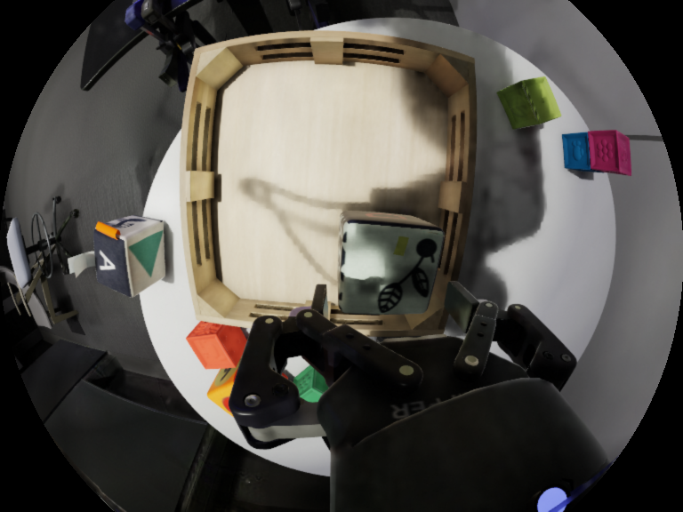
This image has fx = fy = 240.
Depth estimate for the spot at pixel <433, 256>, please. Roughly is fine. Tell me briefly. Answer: 7 inches from the camera.
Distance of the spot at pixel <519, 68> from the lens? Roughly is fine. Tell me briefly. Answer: Depth: 7 inches.
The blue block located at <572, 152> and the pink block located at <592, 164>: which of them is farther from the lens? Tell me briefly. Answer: Looks like the blue block.
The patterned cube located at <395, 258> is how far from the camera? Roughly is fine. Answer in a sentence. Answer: That's 7 inches.
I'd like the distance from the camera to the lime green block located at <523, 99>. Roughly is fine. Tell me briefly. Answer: 7 inches.
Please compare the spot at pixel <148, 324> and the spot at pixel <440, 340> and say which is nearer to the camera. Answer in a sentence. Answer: The spot at pixel <440, 340> is the nearer one.
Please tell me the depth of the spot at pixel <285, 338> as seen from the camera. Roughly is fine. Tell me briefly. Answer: About 4 inches.
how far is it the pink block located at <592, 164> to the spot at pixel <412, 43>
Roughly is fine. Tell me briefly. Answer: ~11 inches
